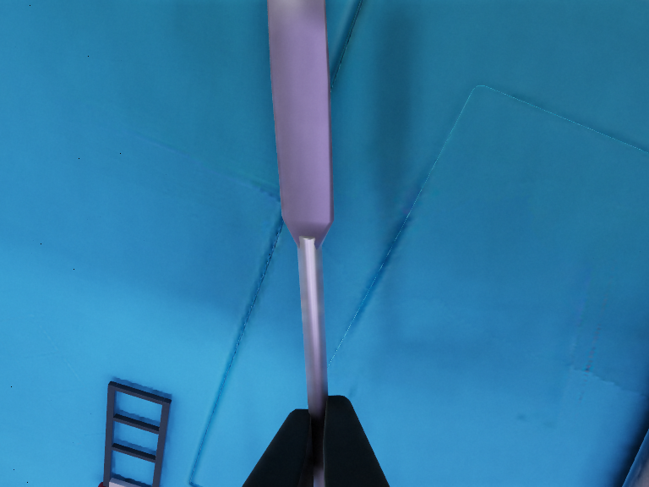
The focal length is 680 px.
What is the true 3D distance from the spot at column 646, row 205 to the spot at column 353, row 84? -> 4.8 centimeters
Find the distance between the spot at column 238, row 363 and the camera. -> 14.0 centimeters
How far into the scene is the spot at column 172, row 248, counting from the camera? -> 12.5 centimeters
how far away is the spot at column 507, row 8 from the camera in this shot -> 9.0 centimeters
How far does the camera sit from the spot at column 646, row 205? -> 10.2 centimeters
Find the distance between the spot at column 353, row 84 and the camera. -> 10.1 centimeters
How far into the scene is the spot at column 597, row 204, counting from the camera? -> 10.4 centimeters
